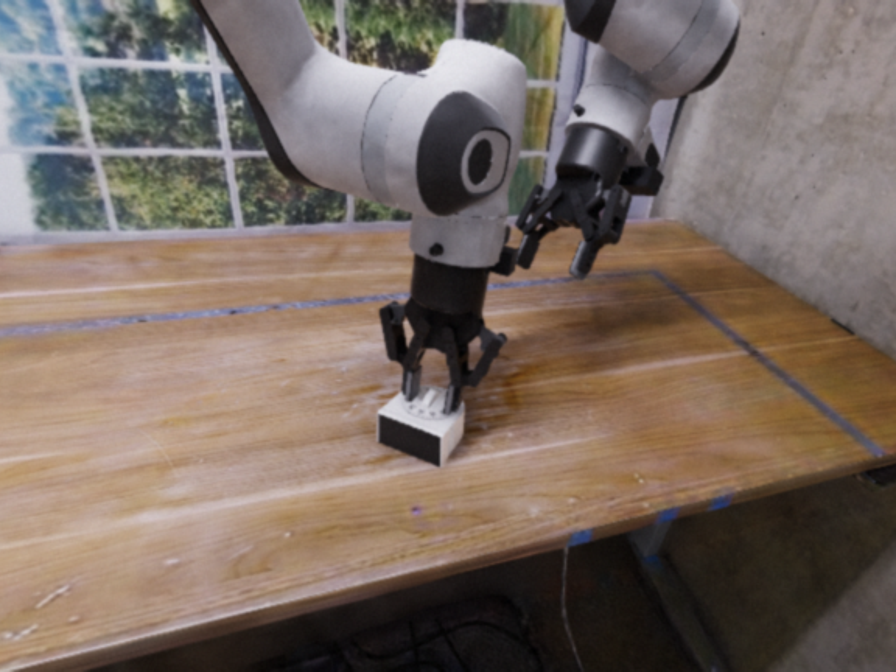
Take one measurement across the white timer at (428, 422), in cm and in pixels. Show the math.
Physical span ≈ 9.3 cm
Edge pixels: (384, 404), (461, 436)
Apparent span = √((461 − 384)² + (436 − 404)²) = 83 px
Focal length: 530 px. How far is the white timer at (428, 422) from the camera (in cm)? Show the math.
Depth = focal length × physical span ÷ apparent span = 530 × 9.3 ÷ 83 = 59.4 cm
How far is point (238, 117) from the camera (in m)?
0.89
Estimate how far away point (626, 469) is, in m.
0.59
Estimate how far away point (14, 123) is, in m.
0.82
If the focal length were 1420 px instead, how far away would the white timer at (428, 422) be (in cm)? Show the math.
Depth = focal length × physical span ÷ apparent span = 1420 × 9.3 ÷ 83 = 159.1 cm
